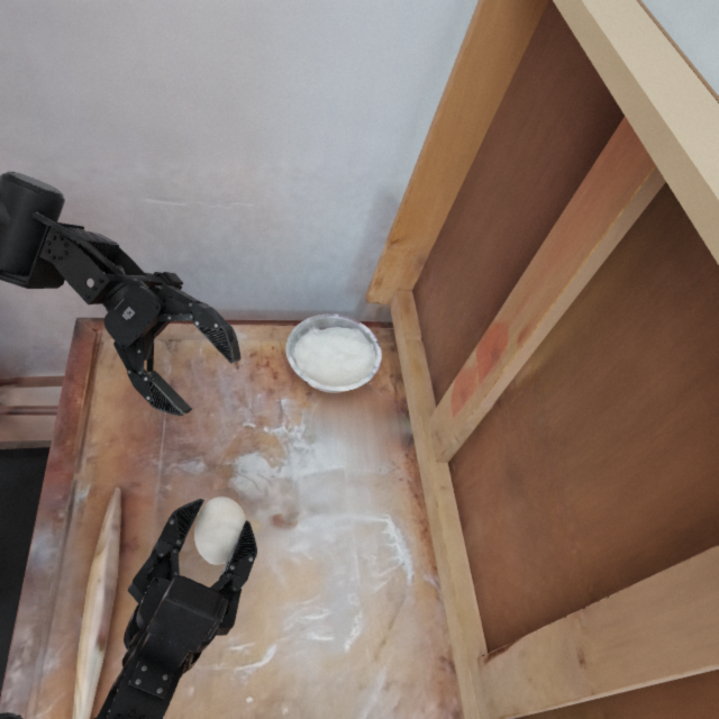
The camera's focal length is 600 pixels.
I wonder if the grey bowl near (310,325) is further away from the camera than the rolling pin near (94,620). Write 1 for yes and 0 for no.
1
Does the spot at (120,542) appear deeper in the image than the spot at (613,401)? Write 1 for yes and 0 for no.
1
Seen from the camera, which is farther off, the spot at (292,444) or the spot at (607,54)?
the spot at (292,444)
What's the camera's distance to the spot at (525,112)? A rough figure will do.
67 cm
the camera and the spot at (71,552) more than 49 cm apart? Write 1 for yes and 0 for no.
1
